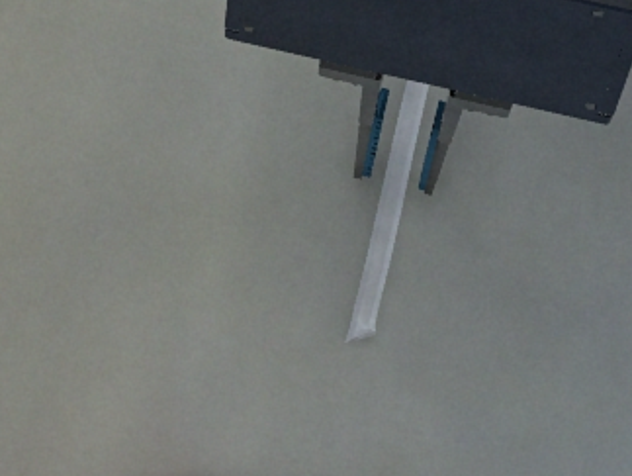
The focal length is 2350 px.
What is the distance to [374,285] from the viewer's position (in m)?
1.010

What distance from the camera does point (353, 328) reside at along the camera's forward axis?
997 millimetres

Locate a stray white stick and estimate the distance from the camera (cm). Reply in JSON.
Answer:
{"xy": [378, 257], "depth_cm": 101.7}

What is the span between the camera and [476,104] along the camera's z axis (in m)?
0.953

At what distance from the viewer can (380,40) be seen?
0.926 meters

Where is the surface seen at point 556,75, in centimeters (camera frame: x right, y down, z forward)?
(9.5, -6.4, 92.2)

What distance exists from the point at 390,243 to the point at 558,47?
0.496ft

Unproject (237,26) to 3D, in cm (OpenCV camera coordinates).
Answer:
(-3.1, -8.4, 93.8)

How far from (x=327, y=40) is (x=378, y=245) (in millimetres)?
122

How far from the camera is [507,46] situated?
0.912 meters

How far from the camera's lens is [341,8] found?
914 mm

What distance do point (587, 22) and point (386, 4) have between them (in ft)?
0.257

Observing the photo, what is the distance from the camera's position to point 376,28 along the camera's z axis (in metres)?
0.920

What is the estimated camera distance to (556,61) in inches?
35.99

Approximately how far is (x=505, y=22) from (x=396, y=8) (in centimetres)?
4.3
